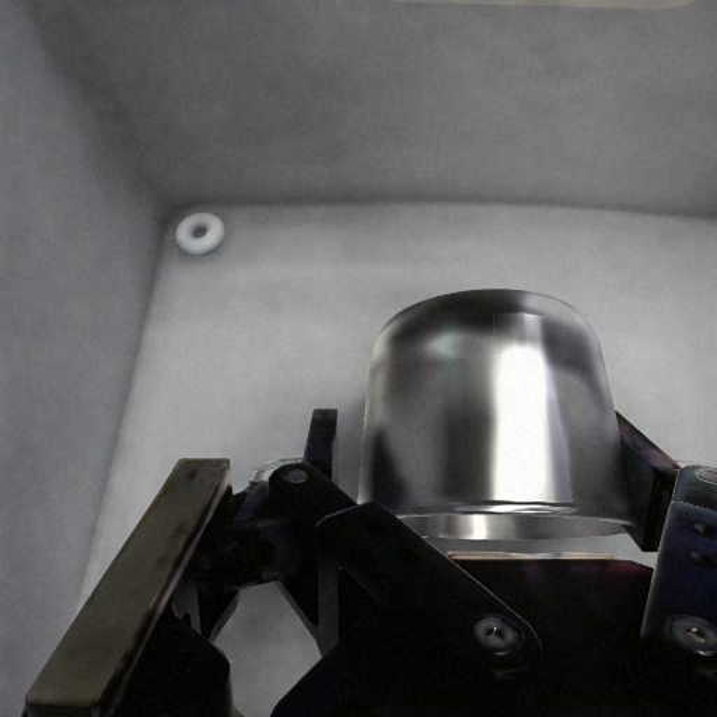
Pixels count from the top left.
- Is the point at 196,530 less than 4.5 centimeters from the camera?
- No
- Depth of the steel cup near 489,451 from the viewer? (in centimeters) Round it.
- Maybe 12 centimeters.
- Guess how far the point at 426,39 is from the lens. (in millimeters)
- The depth is 174 millimeters.
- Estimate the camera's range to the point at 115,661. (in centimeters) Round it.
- The camera is 7 centimeters from the point at 115,661.
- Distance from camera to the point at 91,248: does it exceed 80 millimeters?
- Yes
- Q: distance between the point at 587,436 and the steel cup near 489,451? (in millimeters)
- ~25 millimeters
